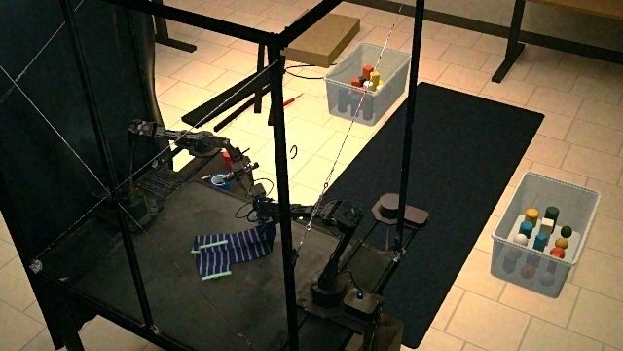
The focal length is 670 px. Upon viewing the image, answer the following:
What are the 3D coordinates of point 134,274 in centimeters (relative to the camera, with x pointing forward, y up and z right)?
(214.2, -31.7, -56.7)

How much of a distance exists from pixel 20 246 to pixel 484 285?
7.381 feet

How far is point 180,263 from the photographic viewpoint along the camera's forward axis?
8.544 ft

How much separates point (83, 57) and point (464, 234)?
2638mm

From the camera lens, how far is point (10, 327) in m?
3.330

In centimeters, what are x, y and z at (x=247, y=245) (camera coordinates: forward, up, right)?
(266.2, -27.8, -25.4)

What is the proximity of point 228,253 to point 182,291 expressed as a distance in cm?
24.0

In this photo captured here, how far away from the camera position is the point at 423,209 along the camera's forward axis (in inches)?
155.75

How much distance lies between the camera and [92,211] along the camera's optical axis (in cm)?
280.6

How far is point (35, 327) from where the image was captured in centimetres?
332.7

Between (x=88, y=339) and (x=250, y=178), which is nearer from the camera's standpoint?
(x=250, y=178)

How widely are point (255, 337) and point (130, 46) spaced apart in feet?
4.170

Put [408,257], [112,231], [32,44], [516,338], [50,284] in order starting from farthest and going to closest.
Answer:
[408,257] → [516,338] → [112,231] → [50,284] → [32,44]

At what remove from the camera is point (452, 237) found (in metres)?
3.767

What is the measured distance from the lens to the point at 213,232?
2.738 m

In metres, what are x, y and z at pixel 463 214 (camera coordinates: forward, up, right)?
(3.917, -0.226, 0.894)

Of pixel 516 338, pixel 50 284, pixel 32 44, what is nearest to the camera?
pixel 32 44

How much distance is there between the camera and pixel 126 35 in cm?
267.0

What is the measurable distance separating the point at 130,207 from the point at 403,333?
1451 mm

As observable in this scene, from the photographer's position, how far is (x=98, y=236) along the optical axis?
2.732 m

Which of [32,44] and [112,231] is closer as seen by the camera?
[32,44]

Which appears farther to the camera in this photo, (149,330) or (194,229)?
(194,229)

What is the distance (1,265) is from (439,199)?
2521 millimetres
